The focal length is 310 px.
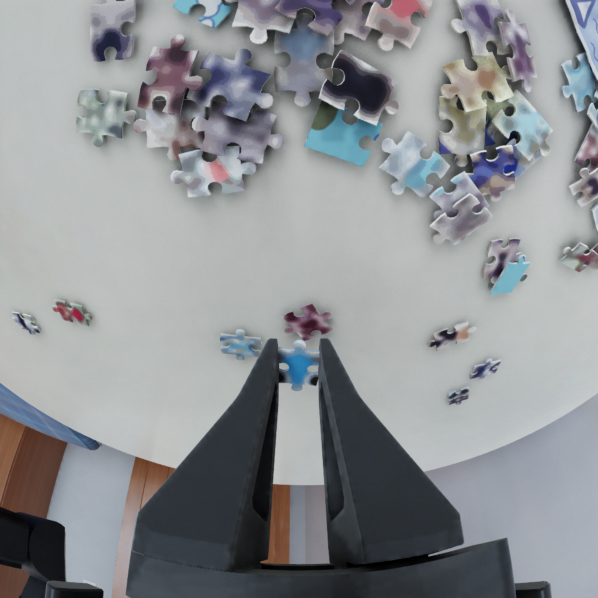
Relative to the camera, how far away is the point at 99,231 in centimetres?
10.6

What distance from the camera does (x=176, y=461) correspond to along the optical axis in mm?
307

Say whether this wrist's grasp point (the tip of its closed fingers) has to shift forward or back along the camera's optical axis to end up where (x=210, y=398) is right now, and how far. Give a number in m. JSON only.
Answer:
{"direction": "forward", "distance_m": 0.081}

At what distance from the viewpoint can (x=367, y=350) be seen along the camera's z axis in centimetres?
15.6

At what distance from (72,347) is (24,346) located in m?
0.058

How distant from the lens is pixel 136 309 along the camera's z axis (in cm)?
13.6

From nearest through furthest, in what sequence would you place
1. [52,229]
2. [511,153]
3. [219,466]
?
[219,466]
[511,153]
[52,229]

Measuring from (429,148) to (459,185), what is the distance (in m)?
0.016

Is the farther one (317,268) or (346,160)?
(317,268)

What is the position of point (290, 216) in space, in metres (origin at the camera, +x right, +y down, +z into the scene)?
(-0.003, -0.029, 0.105)

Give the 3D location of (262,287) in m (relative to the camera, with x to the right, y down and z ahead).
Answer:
(-0.015, -0.005, 0.127)

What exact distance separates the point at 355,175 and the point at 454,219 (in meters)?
0.039

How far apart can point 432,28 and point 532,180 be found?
0.068 meters

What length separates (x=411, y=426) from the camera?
229mm

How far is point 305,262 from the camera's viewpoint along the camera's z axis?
0.118 meters

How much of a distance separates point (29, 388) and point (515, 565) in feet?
2.922

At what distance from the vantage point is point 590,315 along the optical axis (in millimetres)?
141

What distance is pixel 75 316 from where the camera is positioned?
137 mm

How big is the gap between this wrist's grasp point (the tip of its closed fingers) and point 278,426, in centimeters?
13.5

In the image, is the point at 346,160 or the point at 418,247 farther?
the point at 418,247

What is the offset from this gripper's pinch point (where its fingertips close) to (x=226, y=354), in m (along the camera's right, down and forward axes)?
(-0.038, 0.011, 0.046)

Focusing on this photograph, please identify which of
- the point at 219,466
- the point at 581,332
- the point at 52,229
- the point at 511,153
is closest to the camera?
the point at 219,466

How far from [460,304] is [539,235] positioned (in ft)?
0.168

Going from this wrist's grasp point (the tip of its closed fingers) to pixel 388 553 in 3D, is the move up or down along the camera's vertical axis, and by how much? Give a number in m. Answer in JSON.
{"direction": "down", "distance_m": 0.023}

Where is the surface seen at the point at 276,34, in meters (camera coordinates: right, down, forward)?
(-0.006, -0.071, 0.061)

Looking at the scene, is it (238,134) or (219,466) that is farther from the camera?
(238,134)

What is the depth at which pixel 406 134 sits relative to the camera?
81 mm
